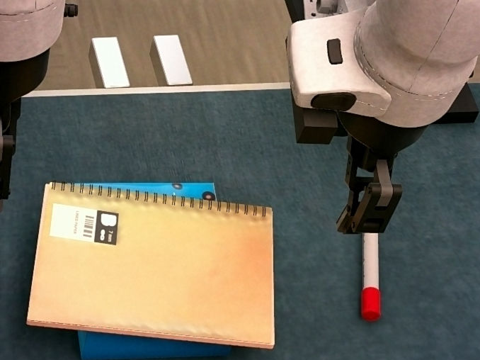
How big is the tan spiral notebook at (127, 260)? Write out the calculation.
True size ≈ 21.3 cm
Edge pixels: (36, 251), (273, 275)
Size in pixels = √((273 - 36)² + (275 - 251)²) = 238 px
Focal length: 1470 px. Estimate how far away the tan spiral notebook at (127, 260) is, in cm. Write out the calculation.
Distance = focal length · true size / size in pixels = 1470 · 21.3 / 238 = 131.6 cm
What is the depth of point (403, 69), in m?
1.02
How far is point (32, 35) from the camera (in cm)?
100.8
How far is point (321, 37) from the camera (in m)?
1.07
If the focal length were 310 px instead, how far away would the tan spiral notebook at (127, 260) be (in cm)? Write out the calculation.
Distance = focal length · true size / size in pixels = 310 · 21.3 / 238 = 27.7 cm
